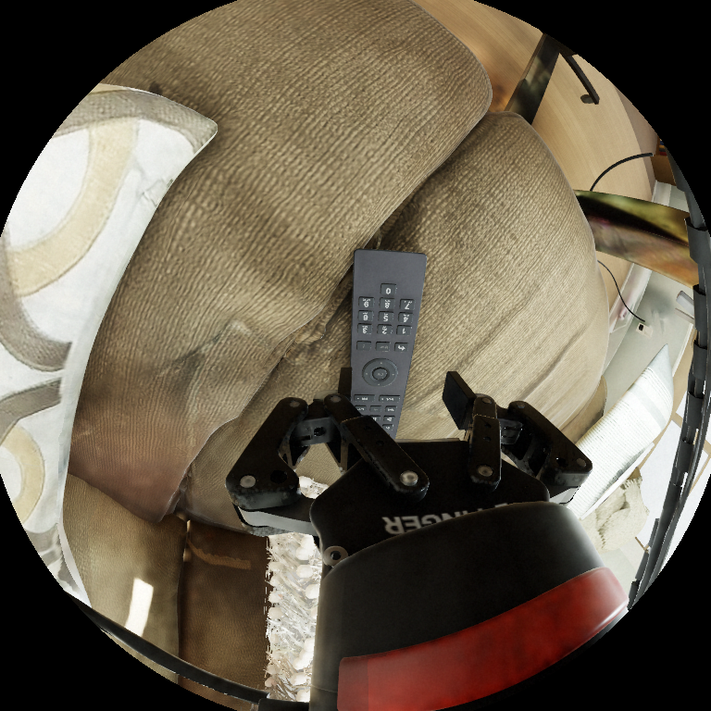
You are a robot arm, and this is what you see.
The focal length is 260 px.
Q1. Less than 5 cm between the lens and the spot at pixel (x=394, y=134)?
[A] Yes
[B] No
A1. [B]

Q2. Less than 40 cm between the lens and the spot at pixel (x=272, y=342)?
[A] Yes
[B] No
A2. [A]

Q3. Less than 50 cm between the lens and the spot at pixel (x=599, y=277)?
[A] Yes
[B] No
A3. [A]

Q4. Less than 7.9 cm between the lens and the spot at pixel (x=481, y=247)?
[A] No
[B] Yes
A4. [A]

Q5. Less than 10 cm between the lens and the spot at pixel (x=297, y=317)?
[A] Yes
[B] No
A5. [B]

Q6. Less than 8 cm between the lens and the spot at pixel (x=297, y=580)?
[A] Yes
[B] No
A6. [B]

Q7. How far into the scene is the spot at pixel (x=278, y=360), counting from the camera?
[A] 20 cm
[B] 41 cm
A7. [A]

